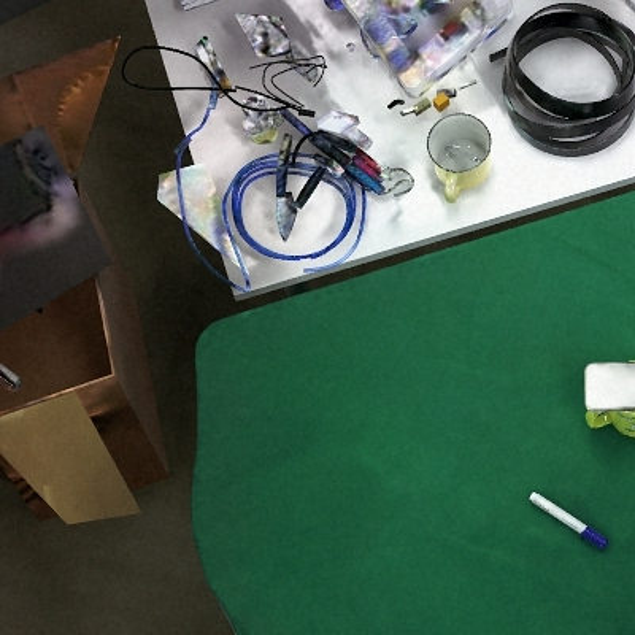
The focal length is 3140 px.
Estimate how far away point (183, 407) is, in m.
5.407
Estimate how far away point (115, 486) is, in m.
4.920
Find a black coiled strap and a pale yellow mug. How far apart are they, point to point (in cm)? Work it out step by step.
Black coiled strap: at (561, 150), depth ≈ 472.5 cm
Pale yellow mug: at (456, 180), depth ≈ 466.4 cm
Offset across the image ≈ 16.4 cm
Depth offset = 472.5 − 466.4 = 6.1 cm
Straight-line distance = √(offset across the image² + depth offset²) = √(16.4² + 6.1²) = 17.5 cm
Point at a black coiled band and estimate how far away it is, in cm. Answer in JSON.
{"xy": [584, 21], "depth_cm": 479.7}
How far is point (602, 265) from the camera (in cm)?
465.4
